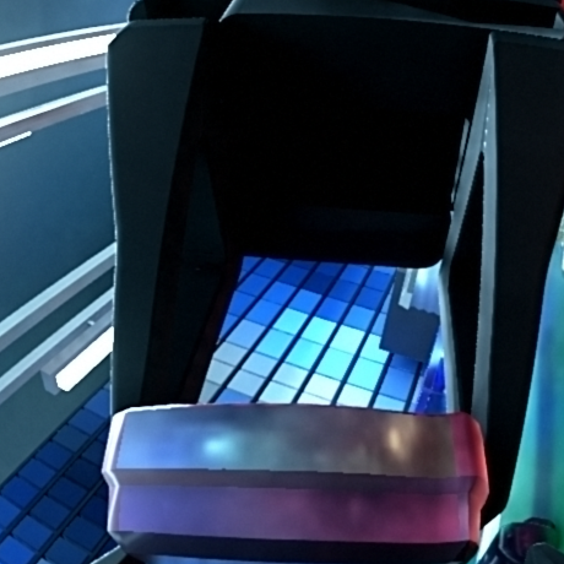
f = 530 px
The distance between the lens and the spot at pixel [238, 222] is 13 centimeters.
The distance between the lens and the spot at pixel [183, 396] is 9 centimeters.
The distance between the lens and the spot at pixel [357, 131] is 13 centimeters.
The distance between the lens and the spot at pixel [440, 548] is 5 centimeters.
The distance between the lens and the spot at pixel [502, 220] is 7 centimeters.
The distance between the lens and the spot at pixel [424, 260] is 13 centimeters.
